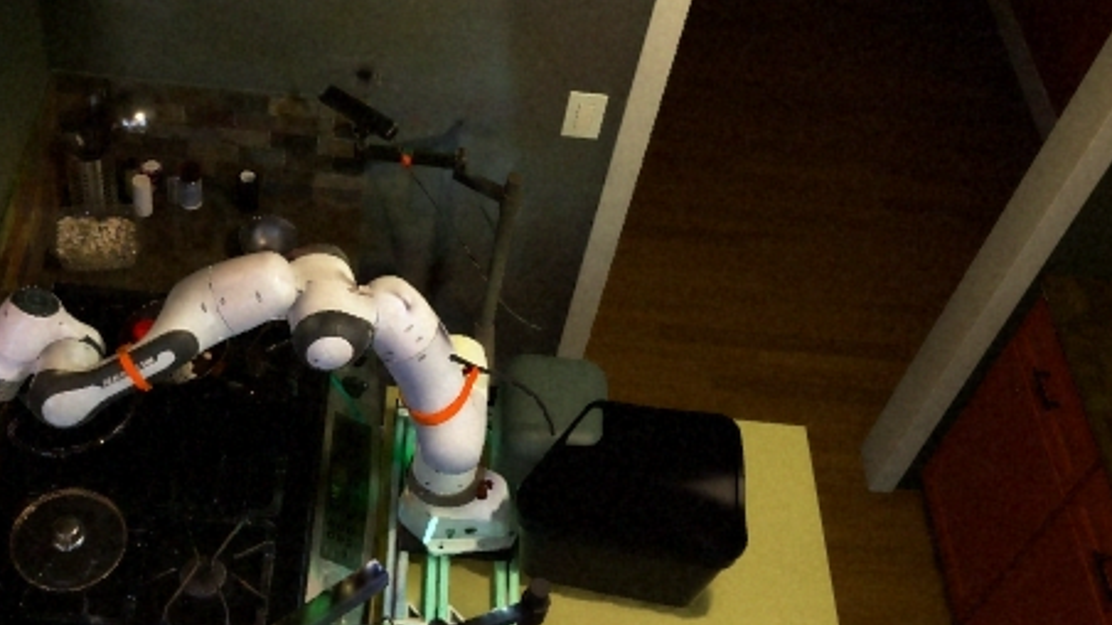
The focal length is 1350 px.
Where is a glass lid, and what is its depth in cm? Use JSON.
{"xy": [52, 545], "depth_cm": 222.3}
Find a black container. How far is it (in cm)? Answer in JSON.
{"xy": [672, 586], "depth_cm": 239.2}
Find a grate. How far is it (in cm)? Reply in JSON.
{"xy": [173, 468], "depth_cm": 240.7}
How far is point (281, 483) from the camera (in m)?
2.41
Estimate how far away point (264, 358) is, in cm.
261.6
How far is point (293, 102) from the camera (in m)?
2.71
